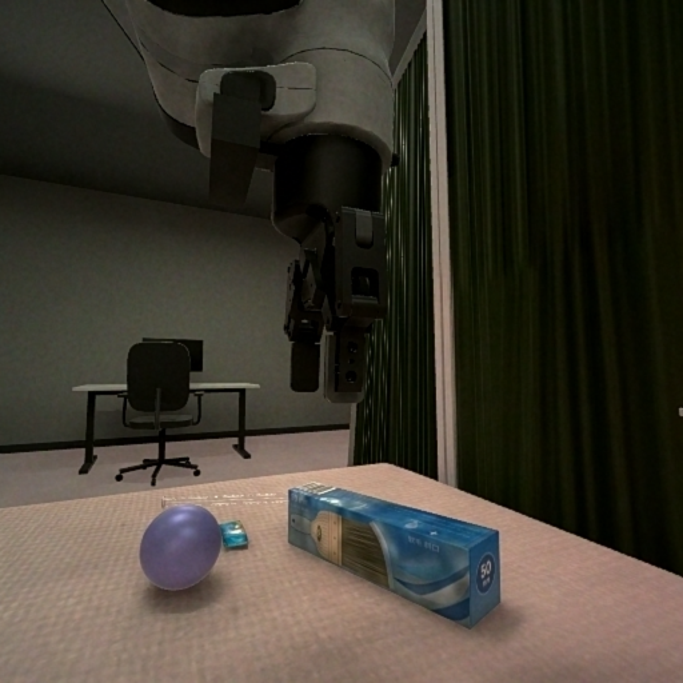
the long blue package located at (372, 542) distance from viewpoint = 13 inches
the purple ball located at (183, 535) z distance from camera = 12 inches
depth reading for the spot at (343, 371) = 8 inches
